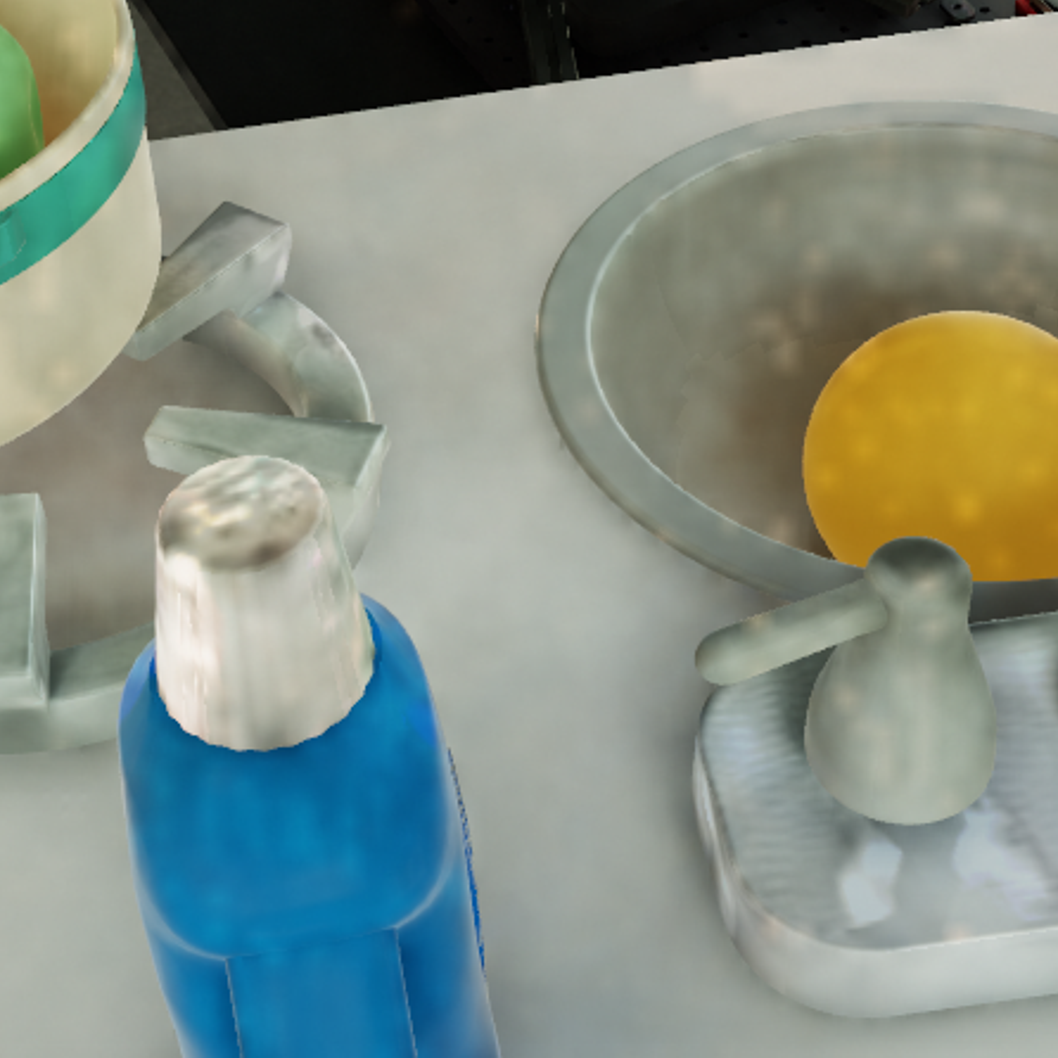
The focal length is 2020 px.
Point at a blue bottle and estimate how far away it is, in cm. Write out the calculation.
Position in the image: (349, 840)
Opposite edges: (130, 865), (467, 819)
Apparent size = √((467 − 130)² + (865 − 819)²) = 340 px
Actual size ≈ 4.1 cm
Depth = focal length × actual size ÷ apparent size = 2020 × 4.1 ÷ 340 = 24.4 cm
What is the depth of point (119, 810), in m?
0.350
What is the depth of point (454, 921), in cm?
24.2
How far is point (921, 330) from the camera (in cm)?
41.7
